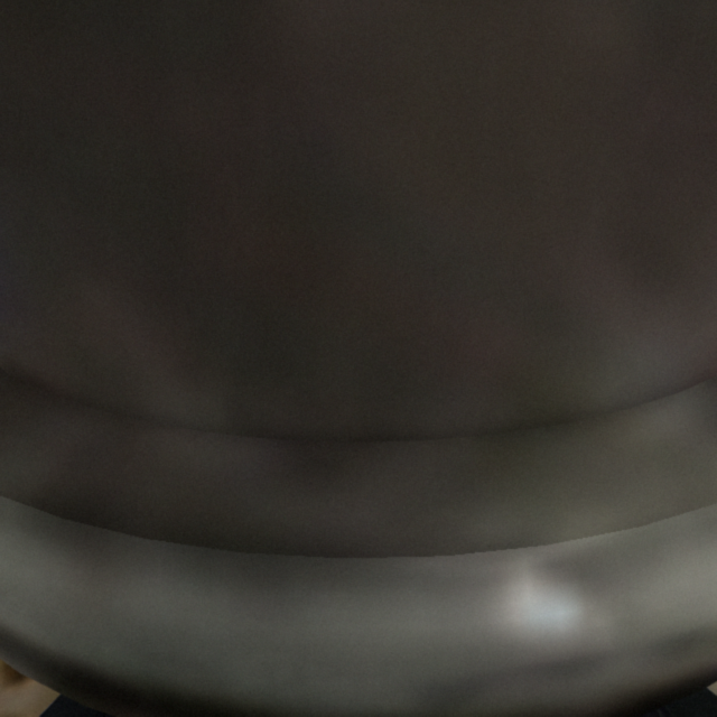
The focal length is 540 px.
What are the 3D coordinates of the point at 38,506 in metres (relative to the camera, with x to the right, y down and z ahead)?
(-0.021, 0.010, 0.036)

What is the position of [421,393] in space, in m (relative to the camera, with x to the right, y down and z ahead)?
(0.004, 0.002, 0.036)

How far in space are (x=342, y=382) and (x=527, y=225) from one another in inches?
0.57

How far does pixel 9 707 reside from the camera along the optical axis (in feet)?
0.390

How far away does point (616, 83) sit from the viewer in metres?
0.028

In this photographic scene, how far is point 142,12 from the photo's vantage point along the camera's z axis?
1.03 inches

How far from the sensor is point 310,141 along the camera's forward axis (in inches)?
1.10

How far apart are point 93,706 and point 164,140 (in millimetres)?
39

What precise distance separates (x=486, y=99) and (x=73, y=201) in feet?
0.080

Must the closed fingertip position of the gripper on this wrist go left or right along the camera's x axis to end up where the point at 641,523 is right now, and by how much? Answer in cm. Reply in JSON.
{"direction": "right", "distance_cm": 1.6}

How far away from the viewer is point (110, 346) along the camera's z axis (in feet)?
0.123

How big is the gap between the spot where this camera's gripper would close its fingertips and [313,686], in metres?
0.070

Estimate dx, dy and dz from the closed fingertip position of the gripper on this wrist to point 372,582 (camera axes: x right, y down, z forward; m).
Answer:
(-0.001, -0.031, -0.066)

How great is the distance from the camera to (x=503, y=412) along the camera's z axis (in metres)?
0.037

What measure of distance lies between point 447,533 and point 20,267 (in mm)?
34

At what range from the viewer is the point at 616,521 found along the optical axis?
33 mm

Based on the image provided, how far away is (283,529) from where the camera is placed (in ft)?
0.108

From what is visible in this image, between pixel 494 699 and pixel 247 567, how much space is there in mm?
17

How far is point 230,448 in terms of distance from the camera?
38 millimetres

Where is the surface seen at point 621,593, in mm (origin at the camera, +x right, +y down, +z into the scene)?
(16, 14, 32)
